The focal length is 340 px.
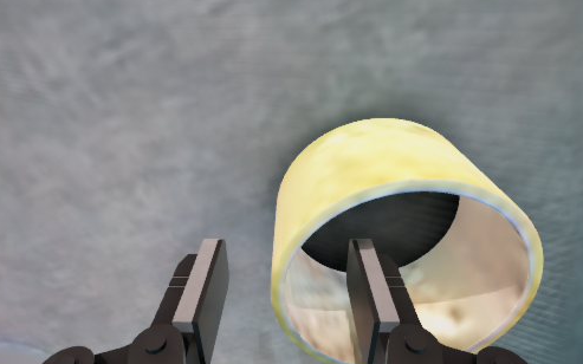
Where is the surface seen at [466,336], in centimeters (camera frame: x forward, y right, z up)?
(12.6, 6.5, -5.7)

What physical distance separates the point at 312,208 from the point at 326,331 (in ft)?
0.206

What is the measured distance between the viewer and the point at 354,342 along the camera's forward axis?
13.7cm

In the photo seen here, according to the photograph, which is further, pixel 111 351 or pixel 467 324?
pixel 467 324

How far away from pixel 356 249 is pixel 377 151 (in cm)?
3.3

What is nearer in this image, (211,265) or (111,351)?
(111,351)

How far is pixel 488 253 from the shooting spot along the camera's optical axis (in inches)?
5.09

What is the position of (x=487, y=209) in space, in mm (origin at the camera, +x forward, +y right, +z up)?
(123, 70, -10)

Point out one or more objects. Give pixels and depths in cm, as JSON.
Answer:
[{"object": "yellow tape roll", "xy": [496, 280], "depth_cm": 12.4}]

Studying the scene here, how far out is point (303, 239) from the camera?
100mm

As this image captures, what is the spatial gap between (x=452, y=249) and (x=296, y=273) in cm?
7.1

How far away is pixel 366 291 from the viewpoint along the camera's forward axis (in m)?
0.097

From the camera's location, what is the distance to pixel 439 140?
0.123m

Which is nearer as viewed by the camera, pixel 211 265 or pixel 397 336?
pixel 397 336

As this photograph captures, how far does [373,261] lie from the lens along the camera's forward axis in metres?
0.108

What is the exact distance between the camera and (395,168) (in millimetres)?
96

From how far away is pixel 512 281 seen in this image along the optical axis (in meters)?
0.115

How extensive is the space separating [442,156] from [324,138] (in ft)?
0.147
